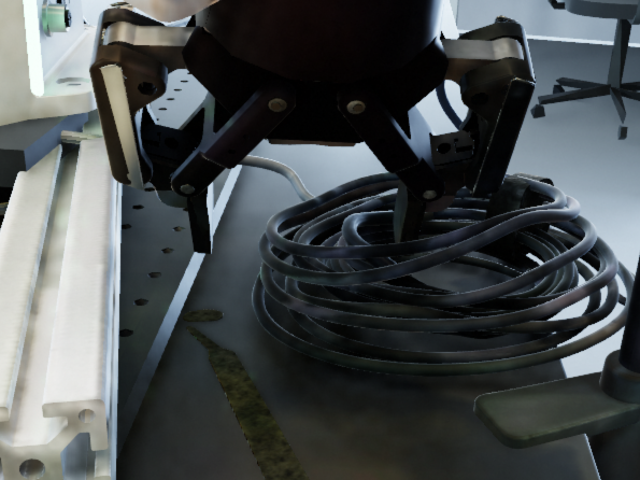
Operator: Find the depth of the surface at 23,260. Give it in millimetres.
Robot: That's 320 millimeters.
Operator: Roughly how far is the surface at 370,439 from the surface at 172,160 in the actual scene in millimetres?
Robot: About 120 millimeters.
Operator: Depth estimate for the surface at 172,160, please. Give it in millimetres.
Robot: About 337 millimeters from the camera.
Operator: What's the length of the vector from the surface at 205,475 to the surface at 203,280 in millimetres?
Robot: About 142 millimeters apart.
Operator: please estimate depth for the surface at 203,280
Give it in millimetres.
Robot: I'd say 428 millimeters.
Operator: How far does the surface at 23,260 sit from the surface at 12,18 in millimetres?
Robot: Just about 151 millimeters.
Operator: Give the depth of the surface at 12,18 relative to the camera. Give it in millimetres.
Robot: Somewhere near 423 millimeters.
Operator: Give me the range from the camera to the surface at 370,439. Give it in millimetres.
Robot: The camera is 318 millimeters from the surface at 370,439.
